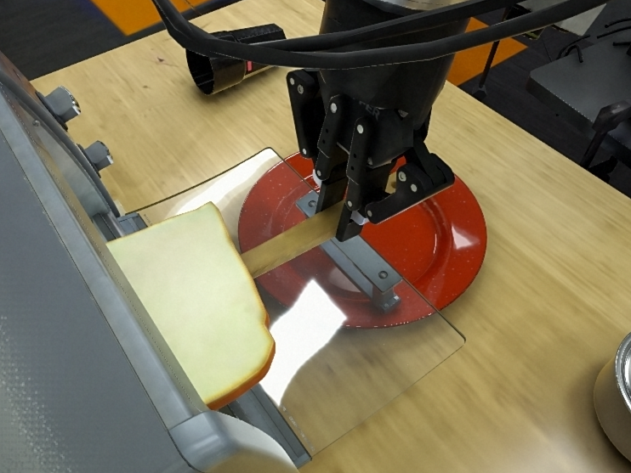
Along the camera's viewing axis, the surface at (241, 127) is 68.7 cm out.
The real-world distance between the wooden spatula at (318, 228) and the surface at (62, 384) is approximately 21.3 cm.
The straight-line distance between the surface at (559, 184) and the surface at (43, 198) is 54.6 cm.
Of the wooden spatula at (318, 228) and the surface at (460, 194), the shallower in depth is the wooden spatula at (318, 228).
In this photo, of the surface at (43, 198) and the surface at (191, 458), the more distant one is the surface at (43, 198).
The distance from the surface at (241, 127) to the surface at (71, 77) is 28.9 cm.
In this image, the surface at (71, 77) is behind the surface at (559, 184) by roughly 15.6 cm.
